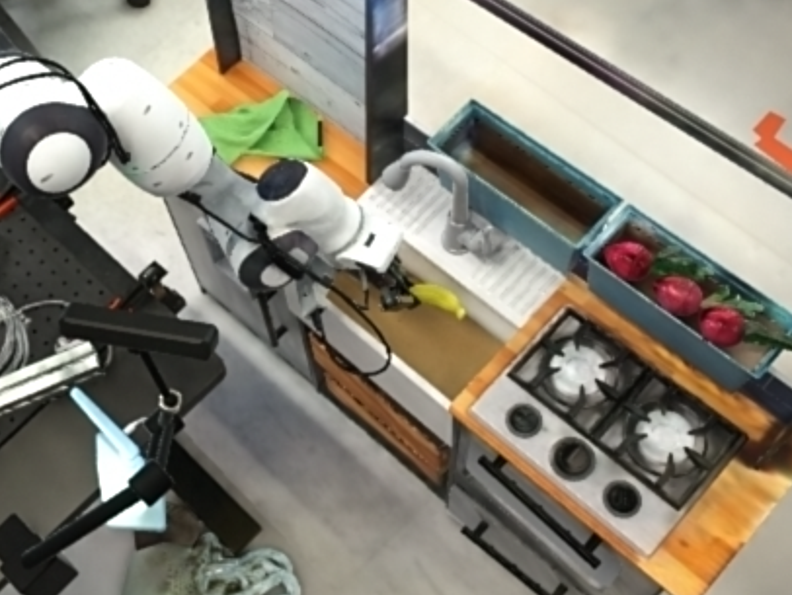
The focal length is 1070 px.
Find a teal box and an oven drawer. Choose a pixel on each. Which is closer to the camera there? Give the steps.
Teal box: pixel (527, 213), depth: about 144.0 cm
Oven drawer: pixel (482, 525), depth: about 181.1 cm
Depths: 144.0 < 181.1
Closer: teal box
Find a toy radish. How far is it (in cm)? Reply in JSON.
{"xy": [685, 291], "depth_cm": 135.8}
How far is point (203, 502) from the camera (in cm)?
202.9
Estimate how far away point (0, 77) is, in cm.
115.1
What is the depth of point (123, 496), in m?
1.194
